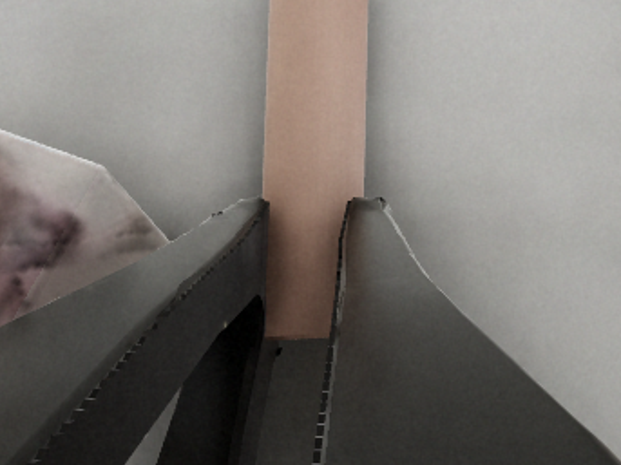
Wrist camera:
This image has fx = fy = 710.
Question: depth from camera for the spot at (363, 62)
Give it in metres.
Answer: 0.10 m.

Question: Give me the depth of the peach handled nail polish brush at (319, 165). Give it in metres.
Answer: 0.09 m.

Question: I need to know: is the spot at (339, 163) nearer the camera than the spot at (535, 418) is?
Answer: No.

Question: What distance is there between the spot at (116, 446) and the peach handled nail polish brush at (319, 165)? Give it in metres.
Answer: 0.05 m.

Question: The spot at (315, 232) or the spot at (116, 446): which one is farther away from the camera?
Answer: The spot at (315, 232).

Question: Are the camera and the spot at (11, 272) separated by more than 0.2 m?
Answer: No.

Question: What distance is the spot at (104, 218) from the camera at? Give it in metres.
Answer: 0.08 m.

